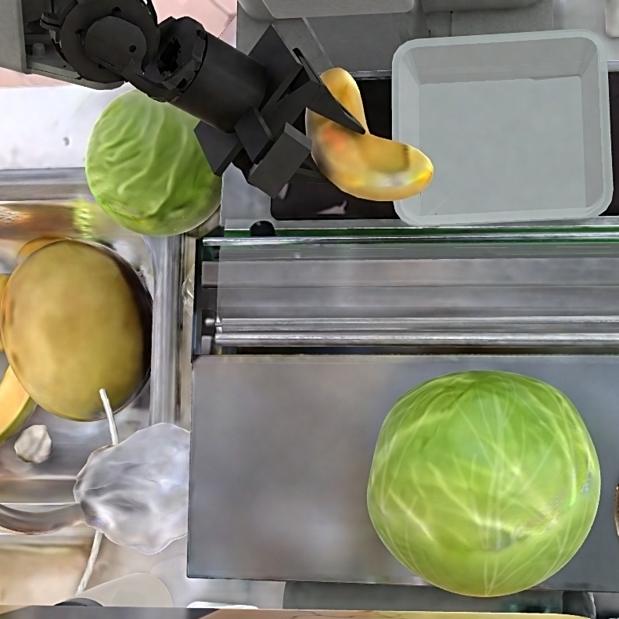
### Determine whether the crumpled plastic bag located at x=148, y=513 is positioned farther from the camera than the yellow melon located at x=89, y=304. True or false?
false

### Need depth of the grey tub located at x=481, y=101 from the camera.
917 millimeters

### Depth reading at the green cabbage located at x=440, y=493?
713 millimeters

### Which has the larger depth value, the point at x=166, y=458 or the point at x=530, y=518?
the point at x=166, y=458

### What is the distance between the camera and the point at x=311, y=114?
848 millimeters

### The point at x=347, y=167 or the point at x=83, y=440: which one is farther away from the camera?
the point at x=83, y=440

